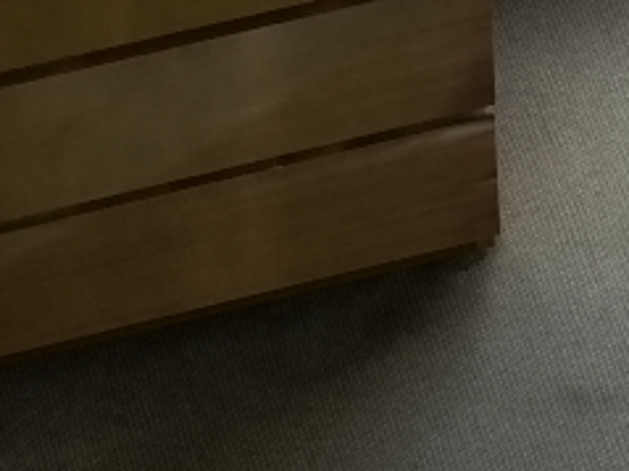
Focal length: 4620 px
Work out how far the dresser drawer at (43, 148) is from the camera's viewpoint. Answer: 4.11 metres
So is the point at (322, 285) further from the camera than 6.8 metres, would you say? True or false? Answer: false
How much distance separates the camera from the point at (540, 298)? Answer: 4.46 metres
how far away is the point at (364, 401) from the dresser drawer at (43, 148) Answer: 0.47 metres
From the point at (369, 261), how far is the point at (564, 17)? Answer: 0.41 metres
Could you estimate how far the point at (369, 261) is from the camera? Answer: 4.40 metres
